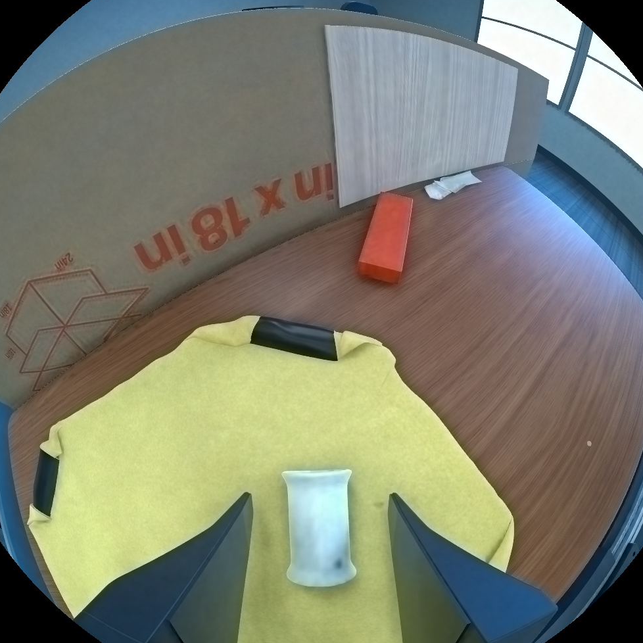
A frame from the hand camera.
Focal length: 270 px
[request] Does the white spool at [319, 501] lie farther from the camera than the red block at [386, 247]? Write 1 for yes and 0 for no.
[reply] 0
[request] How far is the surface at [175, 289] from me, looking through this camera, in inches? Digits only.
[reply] 6.9
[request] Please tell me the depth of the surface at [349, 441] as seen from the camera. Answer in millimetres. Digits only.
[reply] 124
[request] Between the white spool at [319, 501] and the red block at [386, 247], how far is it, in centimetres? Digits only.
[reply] 15.2
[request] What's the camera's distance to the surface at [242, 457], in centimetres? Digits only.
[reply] 11.9
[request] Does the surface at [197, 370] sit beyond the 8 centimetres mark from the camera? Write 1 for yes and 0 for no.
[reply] 1
